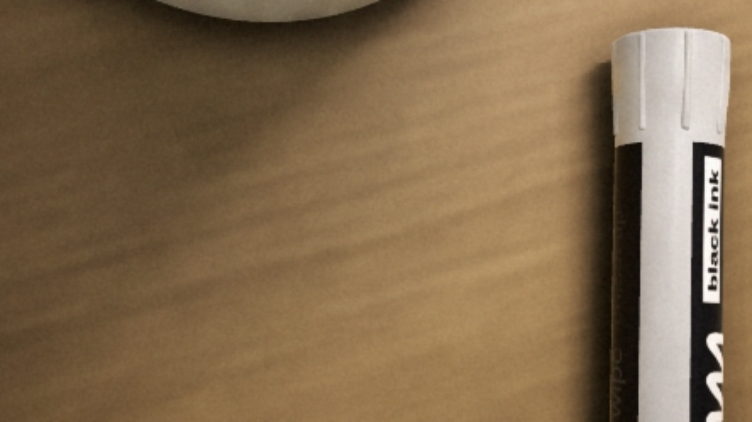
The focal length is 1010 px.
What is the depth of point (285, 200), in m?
0.162
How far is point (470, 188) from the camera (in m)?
0.169
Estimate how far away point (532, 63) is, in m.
0.173
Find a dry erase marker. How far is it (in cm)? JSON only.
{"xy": [664, 344], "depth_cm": 15.5}
